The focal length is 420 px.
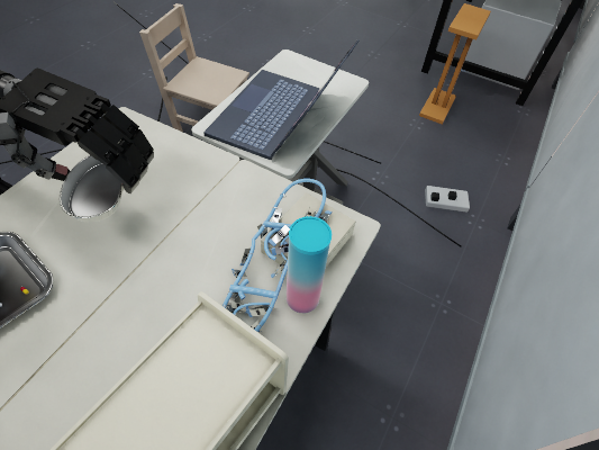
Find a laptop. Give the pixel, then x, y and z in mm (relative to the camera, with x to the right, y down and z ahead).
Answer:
(250, 116), at (-146, -323, 1256)

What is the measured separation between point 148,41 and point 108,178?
3.945ft

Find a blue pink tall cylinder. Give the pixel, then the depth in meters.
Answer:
[309, 280], 0.731 meters

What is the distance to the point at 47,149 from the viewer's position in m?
2.077

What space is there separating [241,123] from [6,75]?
583 mm

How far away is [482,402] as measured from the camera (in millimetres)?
1096

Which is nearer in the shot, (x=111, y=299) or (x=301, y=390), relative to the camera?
(x=111, y=299)

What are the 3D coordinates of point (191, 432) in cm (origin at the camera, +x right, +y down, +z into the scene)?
(-14.1, 27.2, 55.7)

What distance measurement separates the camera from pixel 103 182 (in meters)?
0.846

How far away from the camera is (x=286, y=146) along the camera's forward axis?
1.210 metres

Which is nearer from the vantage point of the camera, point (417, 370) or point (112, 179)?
point (112, 179)

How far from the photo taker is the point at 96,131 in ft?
2.442

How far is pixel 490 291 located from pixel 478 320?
0.152 m

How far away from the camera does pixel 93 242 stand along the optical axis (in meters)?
0.912

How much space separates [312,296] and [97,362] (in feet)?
1.319

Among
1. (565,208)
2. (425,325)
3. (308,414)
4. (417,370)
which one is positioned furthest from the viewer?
(425,325)

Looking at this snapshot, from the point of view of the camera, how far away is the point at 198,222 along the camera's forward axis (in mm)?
957

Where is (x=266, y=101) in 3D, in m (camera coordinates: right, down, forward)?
(-0.100, -0.381, 1.304)

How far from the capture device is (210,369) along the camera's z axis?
607 millimetres
